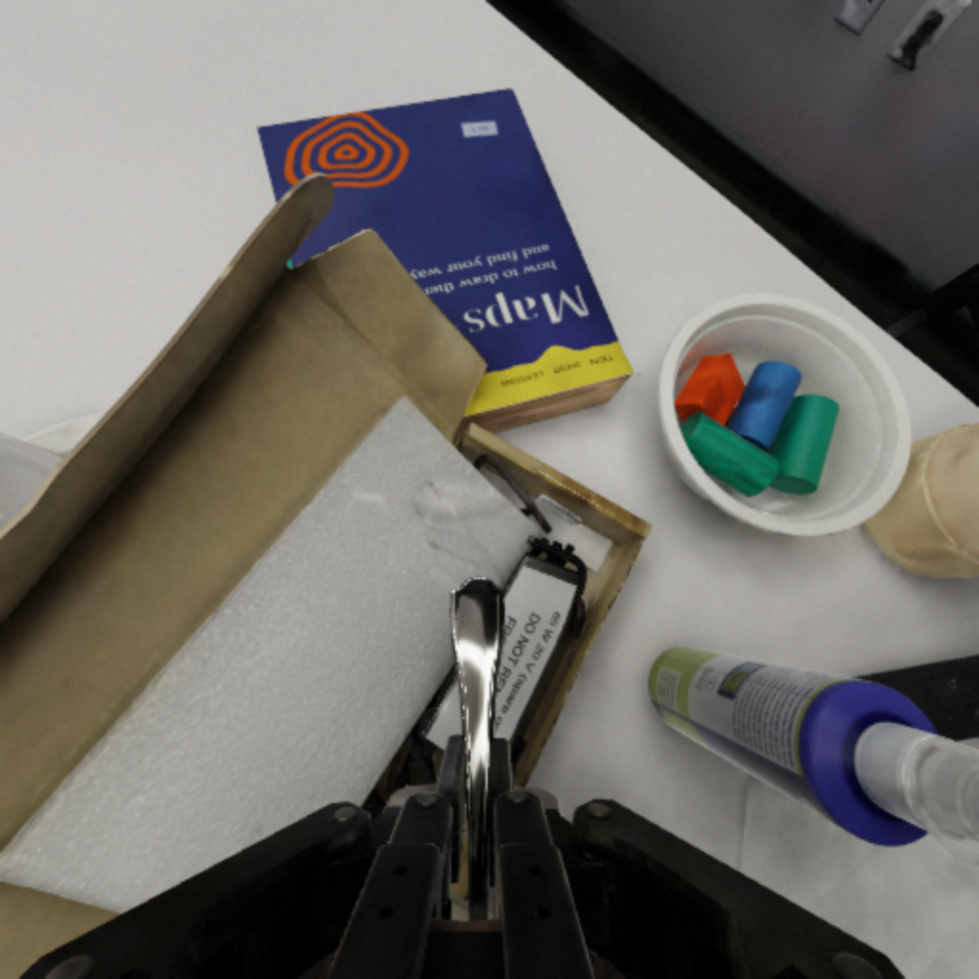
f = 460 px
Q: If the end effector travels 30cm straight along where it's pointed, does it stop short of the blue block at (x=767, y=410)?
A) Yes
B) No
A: B) No
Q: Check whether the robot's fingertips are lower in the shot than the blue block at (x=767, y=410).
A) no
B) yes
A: B) yes
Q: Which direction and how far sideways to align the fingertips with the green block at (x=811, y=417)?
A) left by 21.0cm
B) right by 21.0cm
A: B) right by 21.0cm
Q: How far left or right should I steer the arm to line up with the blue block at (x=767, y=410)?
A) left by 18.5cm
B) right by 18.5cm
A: B) right by 18.5cm
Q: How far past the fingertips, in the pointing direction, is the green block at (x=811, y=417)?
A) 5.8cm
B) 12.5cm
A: B) 12.5cm
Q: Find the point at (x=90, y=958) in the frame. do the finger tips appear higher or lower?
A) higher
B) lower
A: A) higher
